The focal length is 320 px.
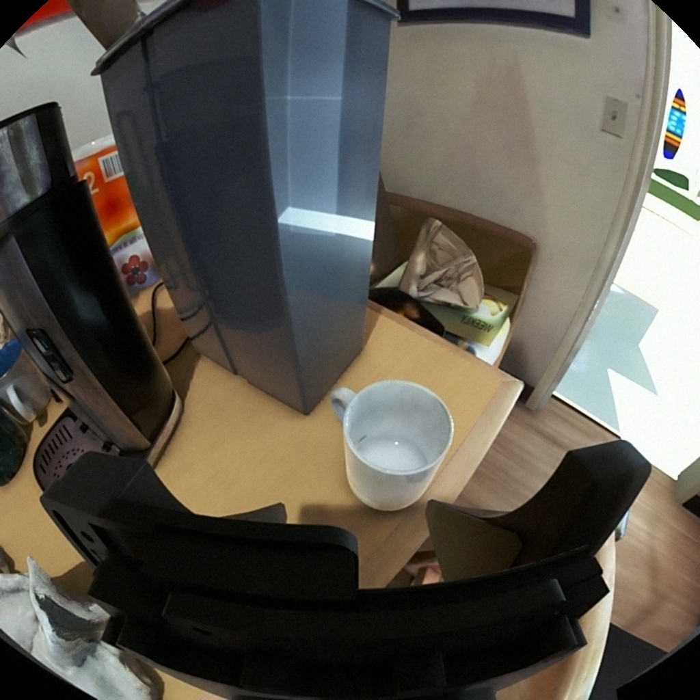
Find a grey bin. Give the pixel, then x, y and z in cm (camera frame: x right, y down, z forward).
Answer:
(288,121), at (-3.2, -12.0, 13.5)

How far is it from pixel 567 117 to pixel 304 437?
40.42 inches

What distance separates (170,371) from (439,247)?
78.3 centimetres

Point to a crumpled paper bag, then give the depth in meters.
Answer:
[444, 277], 0.856 meters

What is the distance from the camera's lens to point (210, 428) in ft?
0.987

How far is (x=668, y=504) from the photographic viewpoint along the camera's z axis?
771mm

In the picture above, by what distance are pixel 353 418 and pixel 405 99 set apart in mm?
1153

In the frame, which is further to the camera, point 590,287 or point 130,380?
point 590,287

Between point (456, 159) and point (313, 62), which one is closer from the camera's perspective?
point (313, 62)

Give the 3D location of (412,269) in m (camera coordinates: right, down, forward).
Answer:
(0.189, -0.242, 0.927)

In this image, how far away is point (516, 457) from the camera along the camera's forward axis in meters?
1.062

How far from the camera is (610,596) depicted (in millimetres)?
92

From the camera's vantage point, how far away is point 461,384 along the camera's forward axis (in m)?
0.342

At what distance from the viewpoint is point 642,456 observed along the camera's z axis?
0.043 meters

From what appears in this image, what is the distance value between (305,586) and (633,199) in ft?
3.454

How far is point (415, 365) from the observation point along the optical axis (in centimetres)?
36.4

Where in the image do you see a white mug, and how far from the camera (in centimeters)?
(392, 447), 28.3 centimeters

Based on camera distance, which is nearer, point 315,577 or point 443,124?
point 315,577

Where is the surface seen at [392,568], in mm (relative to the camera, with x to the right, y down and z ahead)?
(34, 174, 211)

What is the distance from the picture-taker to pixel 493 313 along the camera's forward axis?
2.770ft
